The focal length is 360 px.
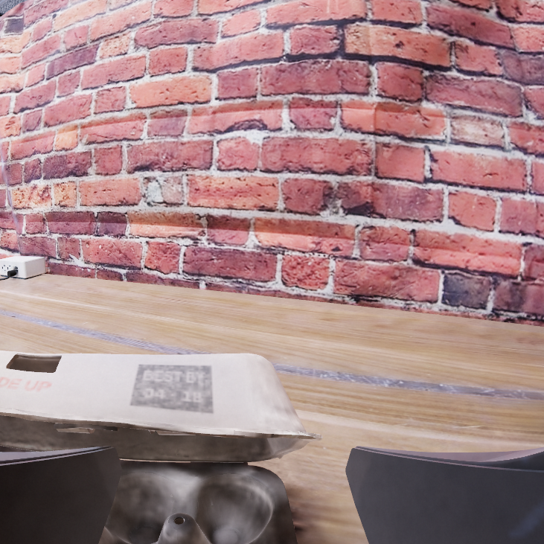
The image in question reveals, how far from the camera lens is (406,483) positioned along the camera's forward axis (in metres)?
0.066

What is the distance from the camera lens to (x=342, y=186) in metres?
0.599

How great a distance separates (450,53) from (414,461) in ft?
2.237

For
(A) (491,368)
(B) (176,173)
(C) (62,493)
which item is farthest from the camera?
(B) (176,173)

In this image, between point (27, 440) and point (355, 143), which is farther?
point (355, 143)

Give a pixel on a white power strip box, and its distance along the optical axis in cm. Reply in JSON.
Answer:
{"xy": [32, 269], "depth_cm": 76.9}

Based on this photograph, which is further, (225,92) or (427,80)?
(225,92)

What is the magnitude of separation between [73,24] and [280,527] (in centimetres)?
104.5

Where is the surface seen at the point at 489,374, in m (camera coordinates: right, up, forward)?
(0.257, -0.113, 0.359)

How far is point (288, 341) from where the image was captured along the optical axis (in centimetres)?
45.1

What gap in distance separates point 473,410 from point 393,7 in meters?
0.614

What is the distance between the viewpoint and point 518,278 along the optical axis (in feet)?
1.696

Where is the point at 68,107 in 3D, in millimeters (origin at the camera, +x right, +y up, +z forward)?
(-472, 406, 705)

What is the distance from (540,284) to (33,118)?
119.3 centimetres

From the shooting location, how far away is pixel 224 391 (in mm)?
109

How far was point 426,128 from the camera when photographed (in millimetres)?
552

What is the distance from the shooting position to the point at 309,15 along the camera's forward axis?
0.531 meters

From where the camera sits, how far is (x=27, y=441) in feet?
0.534
